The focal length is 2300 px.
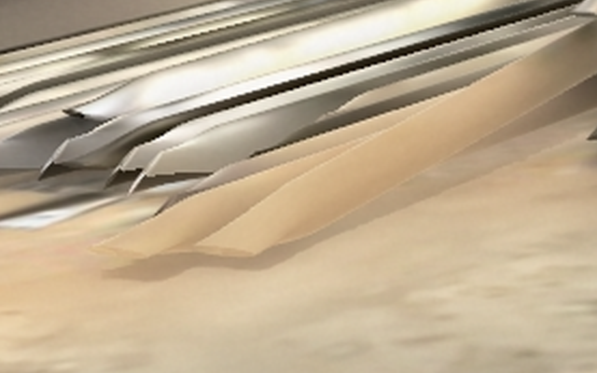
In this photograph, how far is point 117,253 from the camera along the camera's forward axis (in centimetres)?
44.4

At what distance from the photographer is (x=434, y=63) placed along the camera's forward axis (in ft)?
1.892

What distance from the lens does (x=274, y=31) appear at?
658 mm

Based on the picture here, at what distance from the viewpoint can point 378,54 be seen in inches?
23.52

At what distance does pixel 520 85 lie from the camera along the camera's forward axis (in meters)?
0.508

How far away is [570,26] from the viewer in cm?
61.3

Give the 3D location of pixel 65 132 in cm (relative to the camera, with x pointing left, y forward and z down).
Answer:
(5.6, 55.5, -1.3)

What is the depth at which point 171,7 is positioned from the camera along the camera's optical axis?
0.750m

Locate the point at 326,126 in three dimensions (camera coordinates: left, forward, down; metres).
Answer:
(-0.006, 0.516, -0.014)

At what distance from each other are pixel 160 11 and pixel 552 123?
0.215 metres

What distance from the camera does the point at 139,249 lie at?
441 millimetres

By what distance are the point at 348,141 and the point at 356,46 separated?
0.112 metres

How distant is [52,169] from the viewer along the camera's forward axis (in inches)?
21.27

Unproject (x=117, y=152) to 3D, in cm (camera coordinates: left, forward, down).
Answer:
(4.2, 53.1, -0.8)
